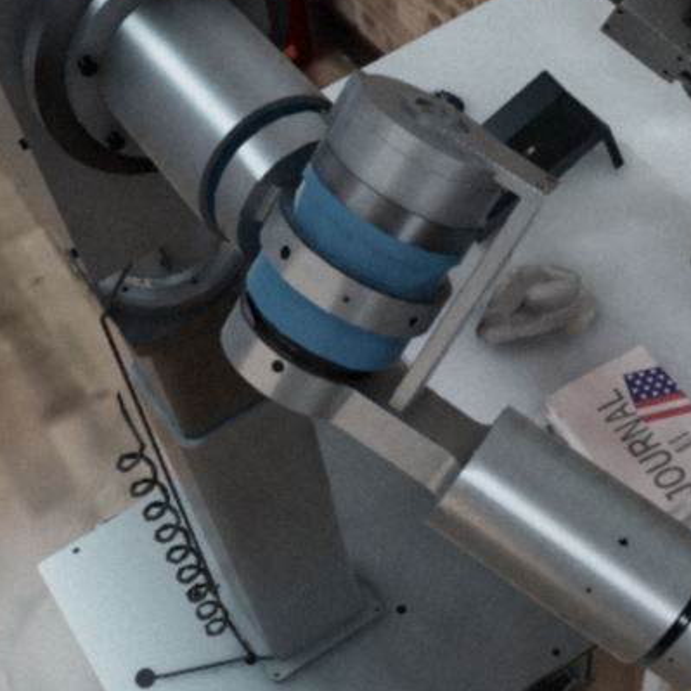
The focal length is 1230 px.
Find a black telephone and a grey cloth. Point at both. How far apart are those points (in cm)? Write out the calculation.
Black telephone: at (551, 148), depth: about 141.1 cm
Grey cloth: at (539, 305), depth: about 133.0 cm
Offset in the image plane: about 18.9 cm
Depth offset = 141.1 - 133.0 = 8.1 cm
Distance = sqrt(offset in the image plane^2 + depth offset^2) = sqrt(18.9^2 + 8.1^2) = 20.6 cm
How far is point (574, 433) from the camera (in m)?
1.212
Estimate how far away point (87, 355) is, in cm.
242.7
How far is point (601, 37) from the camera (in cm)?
161.4
